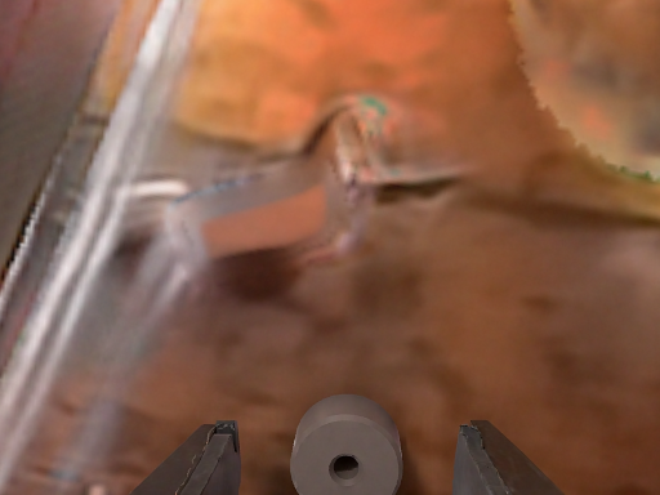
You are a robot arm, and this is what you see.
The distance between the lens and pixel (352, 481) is 103 mm.
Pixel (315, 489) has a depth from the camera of 103 mm.
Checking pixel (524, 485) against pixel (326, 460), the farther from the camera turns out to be pixel (326, 460).
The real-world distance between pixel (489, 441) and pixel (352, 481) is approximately 27 mm.
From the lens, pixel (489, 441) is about 86 mm away.
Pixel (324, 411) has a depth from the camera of 104 mm.
